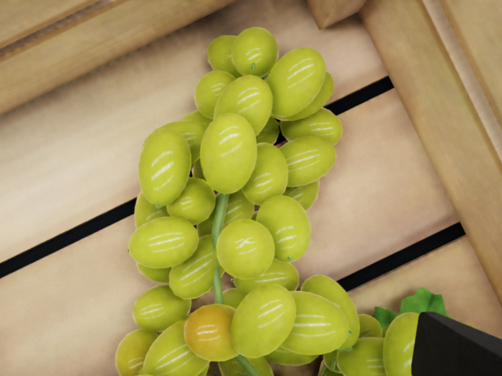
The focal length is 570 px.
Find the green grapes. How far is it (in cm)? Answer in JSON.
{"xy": [304, 330], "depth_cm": 17.8}
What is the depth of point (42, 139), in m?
0.255
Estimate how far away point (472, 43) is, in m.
0.176
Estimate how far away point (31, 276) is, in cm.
25.5
